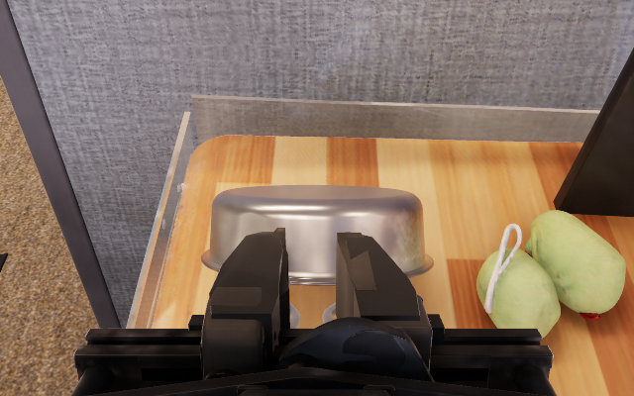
the surface at (x=547, y=340) distance from lens ... 27.2 cm.
line length the surface at (x=164, y=314) to the green plush toy at pixel (x=596, y=284) ... 19.0 cm.
point-to-point distance the surface at (x=13, y=167)–the surface at (x=547, y=340) ... 105.1 cm.
closest between the surface at (x=39, y=80) and the surface at (x=13, y=167) ... The surface at (x=39, y=80).
3D distance between the surface at (x=263, y=276) and the surface at (x=501, y=65) ... 28.1 cm.
the surface at (x=39, y=80) ↔ the surface at (x=141, y=132) distance ... 6.7 cm.
closer one (the surface at (x=263, y=276), the green plush toy at pixel (x=596, y=284)) ... The surface at (x=263, y=276).
distance camera to the surface at (x=501, y=65) ... 36.9 cm.
